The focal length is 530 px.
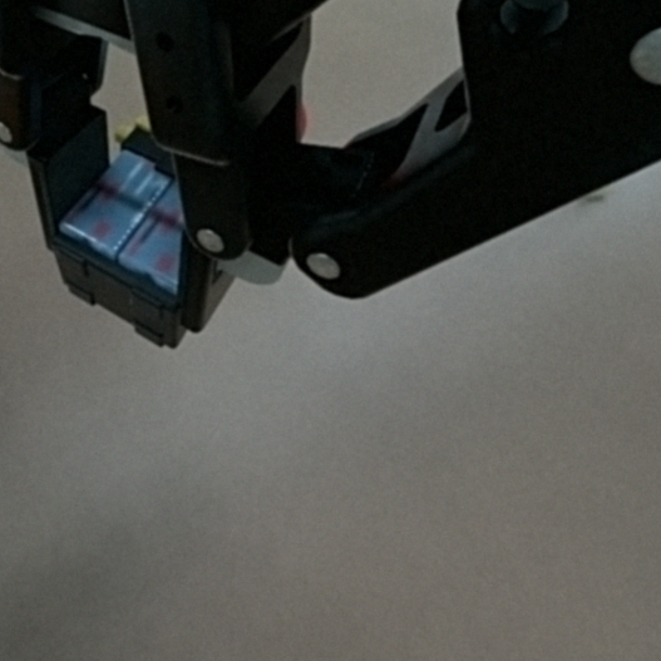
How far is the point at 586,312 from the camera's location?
1.368 feet

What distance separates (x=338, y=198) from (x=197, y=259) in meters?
0.032

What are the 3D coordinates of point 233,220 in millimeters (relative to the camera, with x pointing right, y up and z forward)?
(-15, 17, 81)

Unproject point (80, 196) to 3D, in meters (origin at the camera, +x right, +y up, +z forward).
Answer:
(-0.059, 0.030, 0.115)

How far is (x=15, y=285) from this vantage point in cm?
30.0

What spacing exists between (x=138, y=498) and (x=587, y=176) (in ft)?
0.873

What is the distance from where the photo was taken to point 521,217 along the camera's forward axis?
2.55 inches

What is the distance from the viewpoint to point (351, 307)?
0.367 meters

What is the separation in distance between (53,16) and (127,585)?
0.839 feet

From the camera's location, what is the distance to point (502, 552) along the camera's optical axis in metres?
0.325

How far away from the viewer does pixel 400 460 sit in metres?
0.330

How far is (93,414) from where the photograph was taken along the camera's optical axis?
286 mm

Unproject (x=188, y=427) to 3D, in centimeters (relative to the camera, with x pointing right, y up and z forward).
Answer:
(-7.7, -4.8, 30.0)

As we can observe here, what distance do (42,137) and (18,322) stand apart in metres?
0.239

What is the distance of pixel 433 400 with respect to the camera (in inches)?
13.87

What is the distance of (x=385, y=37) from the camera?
55.2cm
